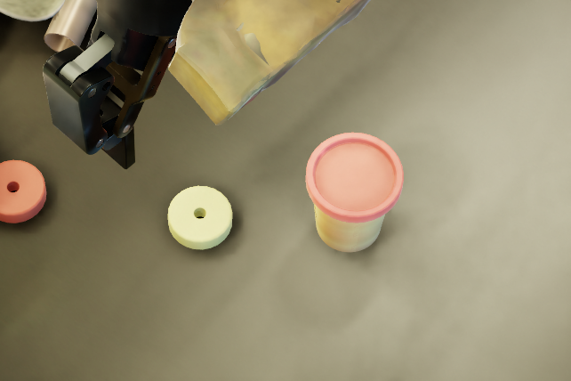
The camera is separated from the small yellow disc @ (202, 201) by 3.9 feet.
